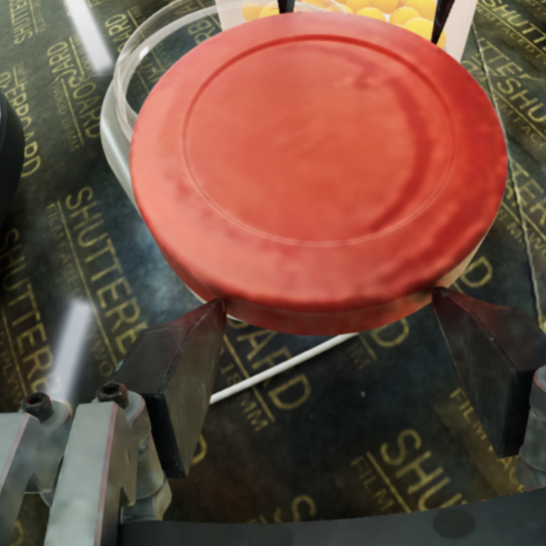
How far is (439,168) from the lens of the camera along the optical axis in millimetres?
140

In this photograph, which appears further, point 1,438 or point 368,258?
point 368,258

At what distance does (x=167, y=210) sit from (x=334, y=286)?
53 mm

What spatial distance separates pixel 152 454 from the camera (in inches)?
2.98

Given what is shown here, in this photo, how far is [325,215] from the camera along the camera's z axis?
0.136 metres

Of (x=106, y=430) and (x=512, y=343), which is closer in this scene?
(x=106, y=430)

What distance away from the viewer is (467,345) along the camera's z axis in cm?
10.1

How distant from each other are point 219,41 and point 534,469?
6.73 inches

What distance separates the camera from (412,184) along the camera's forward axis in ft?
0.453

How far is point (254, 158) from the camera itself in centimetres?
14.6

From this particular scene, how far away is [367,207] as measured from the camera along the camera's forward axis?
0.136 m

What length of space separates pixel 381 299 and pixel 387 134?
0.186ft

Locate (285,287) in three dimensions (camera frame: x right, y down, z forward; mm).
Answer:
(3, 4, 126)

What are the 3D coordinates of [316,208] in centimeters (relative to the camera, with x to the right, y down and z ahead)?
(1.3, -1.9, 13.7)

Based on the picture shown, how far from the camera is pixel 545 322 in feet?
1.176

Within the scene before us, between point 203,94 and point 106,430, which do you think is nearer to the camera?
point 106,430

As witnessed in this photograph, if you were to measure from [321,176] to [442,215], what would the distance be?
0.124 feet
